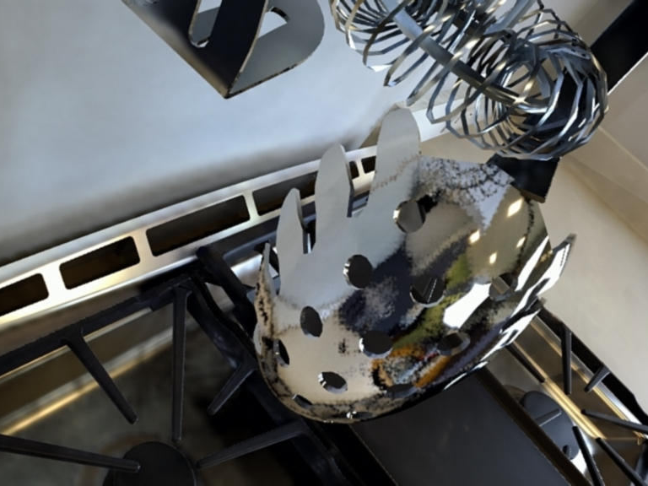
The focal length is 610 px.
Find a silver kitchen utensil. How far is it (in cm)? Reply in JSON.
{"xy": [469, 252], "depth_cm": 10.8}
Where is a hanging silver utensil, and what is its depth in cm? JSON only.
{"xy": [521, 56], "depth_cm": 9.3}
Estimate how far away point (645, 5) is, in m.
0.101
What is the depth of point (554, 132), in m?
0.110
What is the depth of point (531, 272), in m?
0.112
